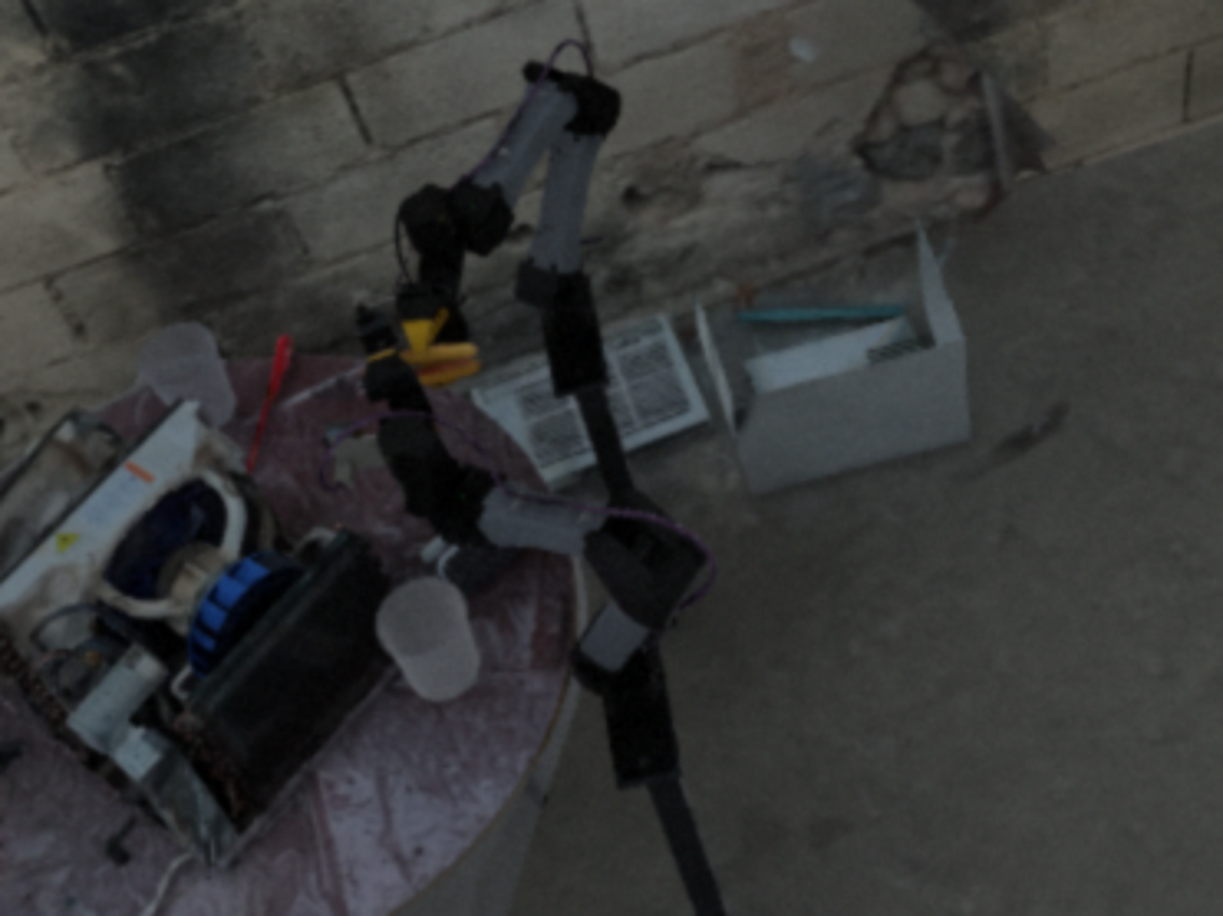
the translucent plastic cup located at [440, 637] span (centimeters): 16
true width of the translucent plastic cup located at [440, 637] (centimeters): 10
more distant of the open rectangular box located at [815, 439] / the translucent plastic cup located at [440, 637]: open rectangular box
